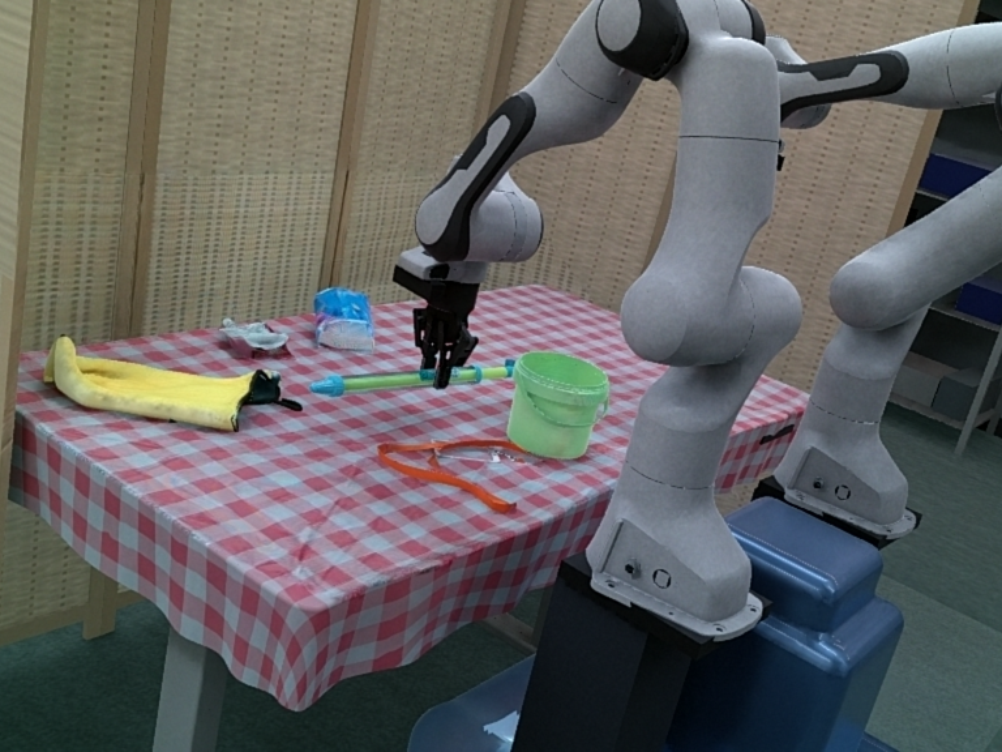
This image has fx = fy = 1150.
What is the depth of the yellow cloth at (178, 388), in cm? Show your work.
Actual size ≈ 34.4 cm
Opposite edges: (45, 366), (302, 410)
Size in pixels = √((302 - 45)² + (410 - 366)²) = 261 px
Distance from the camera = focal length × actual size / size in pixels = 1150 × 34.4 / 261 = 151.6 cm
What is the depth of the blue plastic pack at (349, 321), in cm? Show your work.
Actual size ≈ 9.3 cm
Opposite edges: (315, 321), (371, 321)
Size in pixels = 371 - 315 = 56 px
Distance from the camera = focal length × actual size / size in pixels = 1150 × 9.3 / 56 = 191.0 cm
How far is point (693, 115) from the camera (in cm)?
124.2
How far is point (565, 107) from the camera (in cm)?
140.5
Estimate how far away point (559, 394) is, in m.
1.662
